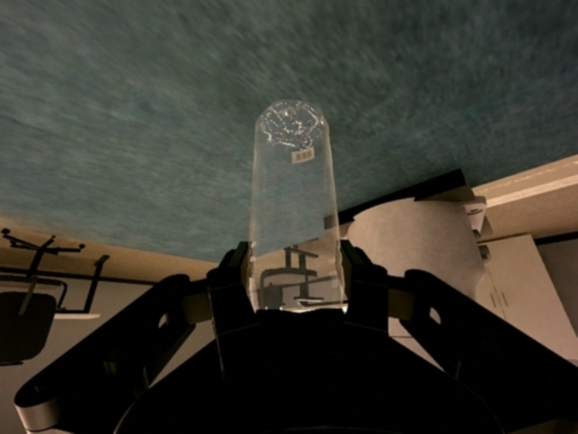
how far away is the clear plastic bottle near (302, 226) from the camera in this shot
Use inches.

4.9 in

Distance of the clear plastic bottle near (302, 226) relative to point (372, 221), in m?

0.190 m

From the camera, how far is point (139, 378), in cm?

6.8 cm

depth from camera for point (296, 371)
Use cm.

6.2 cm

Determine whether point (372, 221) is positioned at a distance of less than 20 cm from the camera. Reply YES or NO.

NO

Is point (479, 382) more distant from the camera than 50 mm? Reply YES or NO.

YES

